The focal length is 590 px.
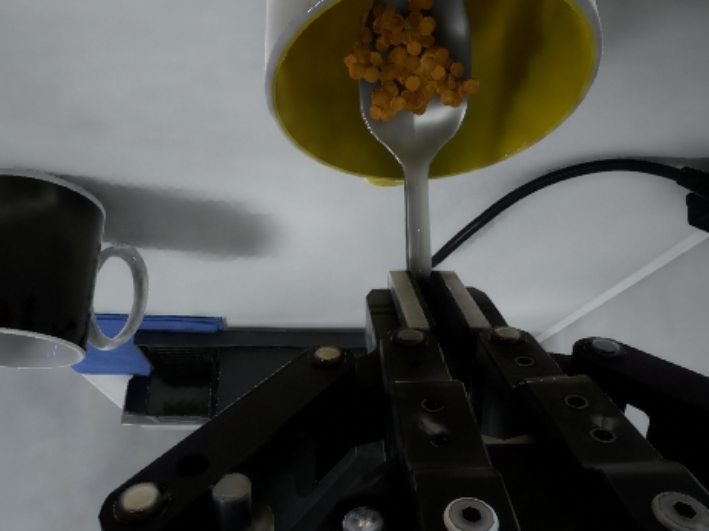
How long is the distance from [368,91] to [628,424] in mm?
111

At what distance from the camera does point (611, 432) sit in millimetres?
91

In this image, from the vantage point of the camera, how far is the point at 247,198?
15.15 inches

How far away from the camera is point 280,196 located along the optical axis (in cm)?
38.5

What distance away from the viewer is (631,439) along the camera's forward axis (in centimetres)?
9.0

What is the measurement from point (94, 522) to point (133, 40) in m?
1.202

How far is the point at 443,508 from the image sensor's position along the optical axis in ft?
0.238

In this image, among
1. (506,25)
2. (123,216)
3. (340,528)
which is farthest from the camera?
(123,216)

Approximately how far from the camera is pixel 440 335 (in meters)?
0.159

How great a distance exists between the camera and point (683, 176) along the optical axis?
1.168ft

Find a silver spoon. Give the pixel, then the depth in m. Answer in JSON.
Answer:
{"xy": [414, 136], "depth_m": 0.172}

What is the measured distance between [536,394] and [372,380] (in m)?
0.034

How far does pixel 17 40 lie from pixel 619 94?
0.284 metres

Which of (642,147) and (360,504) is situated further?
(642,147)

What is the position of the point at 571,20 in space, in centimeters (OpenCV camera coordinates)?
(5.5, -6.2, 15.6)

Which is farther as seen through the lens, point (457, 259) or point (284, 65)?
point (457, 259)

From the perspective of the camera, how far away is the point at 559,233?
45.1cm

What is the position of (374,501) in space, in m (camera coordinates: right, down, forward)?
(0.003, 0.034, 0.086)
